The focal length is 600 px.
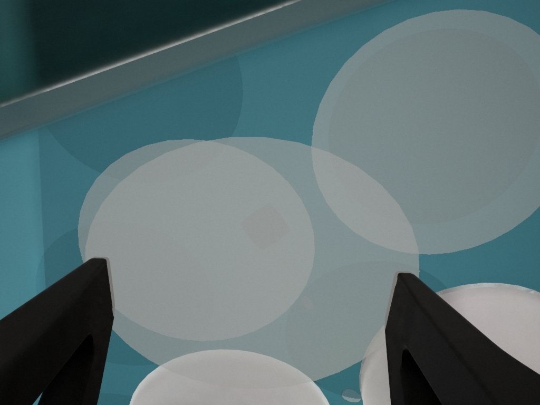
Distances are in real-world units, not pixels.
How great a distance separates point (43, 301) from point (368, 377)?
0.361 feet

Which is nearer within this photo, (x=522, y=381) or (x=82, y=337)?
(x=522, y=381)

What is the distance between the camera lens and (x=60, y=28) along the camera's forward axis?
2.15 inches

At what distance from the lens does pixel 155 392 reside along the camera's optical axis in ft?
0.574

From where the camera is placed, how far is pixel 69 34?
5.5cm

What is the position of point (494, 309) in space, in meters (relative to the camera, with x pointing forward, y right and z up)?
(0.160, 0.060, -0.028)

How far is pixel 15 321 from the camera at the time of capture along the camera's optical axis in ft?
0.272

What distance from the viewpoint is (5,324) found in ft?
0.269

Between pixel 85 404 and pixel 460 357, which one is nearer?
pixel 460 357

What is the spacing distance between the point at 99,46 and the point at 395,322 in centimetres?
7.8

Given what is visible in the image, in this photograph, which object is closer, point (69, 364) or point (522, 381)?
point (522, 381)

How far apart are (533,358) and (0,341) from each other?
0.126 m

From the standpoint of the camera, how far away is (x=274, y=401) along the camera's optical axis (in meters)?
0.168

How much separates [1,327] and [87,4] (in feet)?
0.158

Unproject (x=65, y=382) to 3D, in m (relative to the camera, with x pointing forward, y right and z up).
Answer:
(0.102, -0.035, -0.030)

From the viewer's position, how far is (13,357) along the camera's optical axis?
0.074m

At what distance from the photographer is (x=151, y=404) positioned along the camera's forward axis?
174mm
